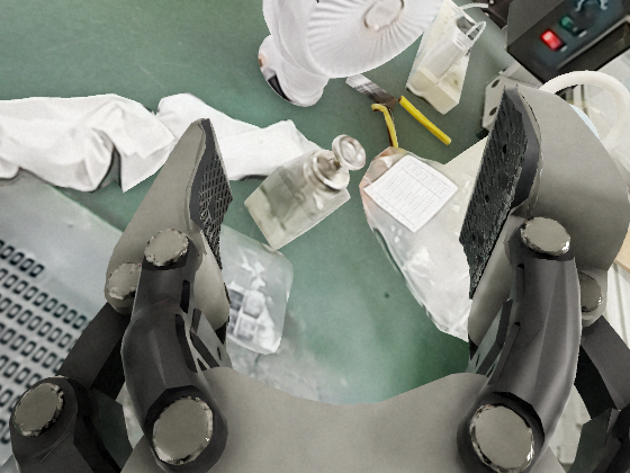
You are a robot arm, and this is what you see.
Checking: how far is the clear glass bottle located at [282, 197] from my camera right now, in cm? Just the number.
33.7
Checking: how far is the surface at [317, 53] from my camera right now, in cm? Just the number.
36.5
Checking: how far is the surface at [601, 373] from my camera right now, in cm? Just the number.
8.4
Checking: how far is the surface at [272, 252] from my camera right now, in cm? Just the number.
37.6
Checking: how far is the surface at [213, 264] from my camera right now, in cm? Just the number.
10.5
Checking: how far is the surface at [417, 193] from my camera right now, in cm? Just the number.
43.2
